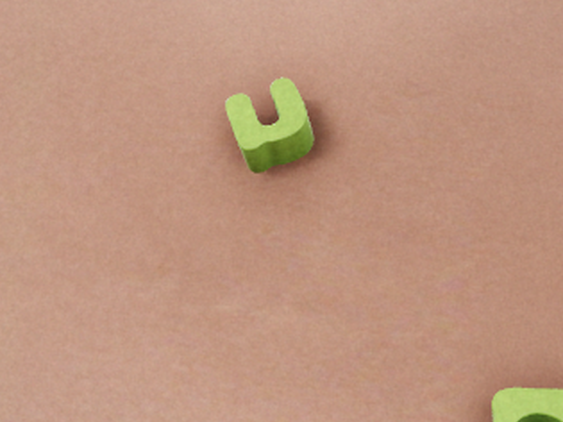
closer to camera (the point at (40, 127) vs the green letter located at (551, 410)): The green letter located at (551, 410)
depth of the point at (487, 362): 223 mm
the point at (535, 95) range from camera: 265 mm
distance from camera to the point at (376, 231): 251 mm
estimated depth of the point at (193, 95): 294 mm
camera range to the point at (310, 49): 295 mm
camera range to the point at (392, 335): 233 mm
